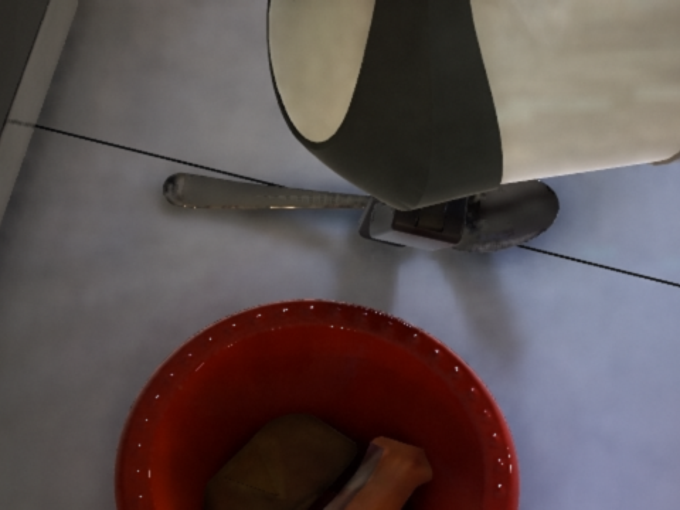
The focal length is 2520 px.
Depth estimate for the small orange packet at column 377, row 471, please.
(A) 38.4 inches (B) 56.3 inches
A
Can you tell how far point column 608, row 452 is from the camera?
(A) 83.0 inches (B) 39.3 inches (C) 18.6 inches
B
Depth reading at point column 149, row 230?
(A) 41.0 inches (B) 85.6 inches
A
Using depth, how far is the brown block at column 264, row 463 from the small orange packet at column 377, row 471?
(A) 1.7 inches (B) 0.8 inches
A
